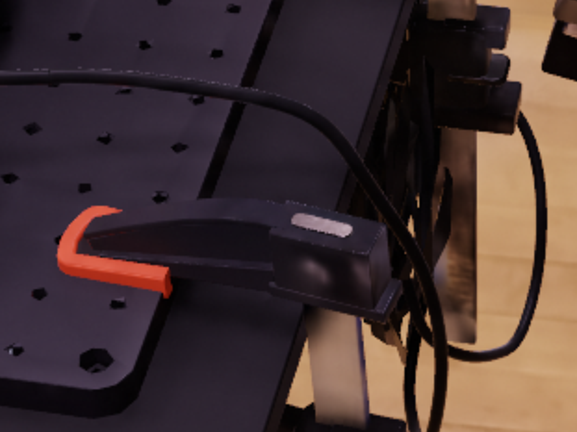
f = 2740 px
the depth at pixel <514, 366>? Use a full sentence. From the look of it, pixel <514, 366> is 1.9 m from the camera.
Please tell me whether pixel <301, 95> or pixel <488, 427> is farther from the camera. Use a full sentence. Of pixel <301, 95> and pixel <488, 427>, the one sitting further away is pixel <488, 427>.
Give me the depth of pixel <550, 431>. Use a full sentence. The camera is separated from pixel <550, 431> by 1.9 m.
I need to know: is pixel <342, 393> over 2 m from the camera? nope
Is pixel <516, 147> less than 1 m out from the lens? nope
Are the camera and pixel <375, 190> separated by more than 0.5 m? yep
